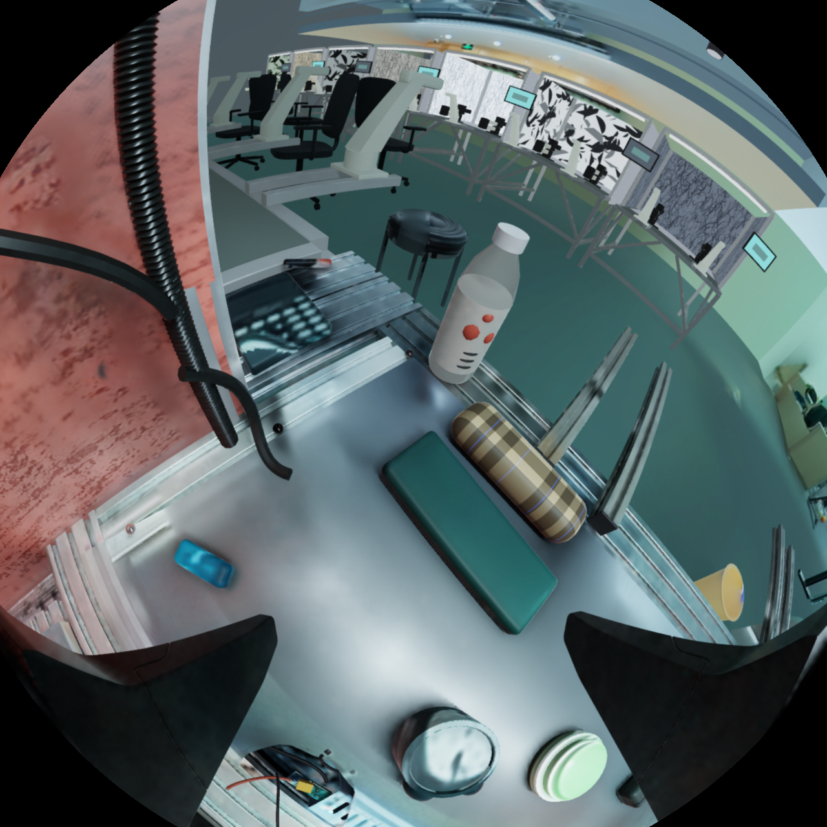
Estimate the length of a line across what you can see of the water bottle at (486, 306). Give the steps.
True size ~ 5.8 cm
Edge pixels: (453, 292), (506, 315)
Apparent size = sqrt((506 - 453)**2 + (315 - 292)**2) = 58 px
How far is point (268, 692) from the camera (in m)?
0.176
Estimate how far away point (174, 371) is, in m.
0.204
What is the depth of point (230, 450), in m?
0.287
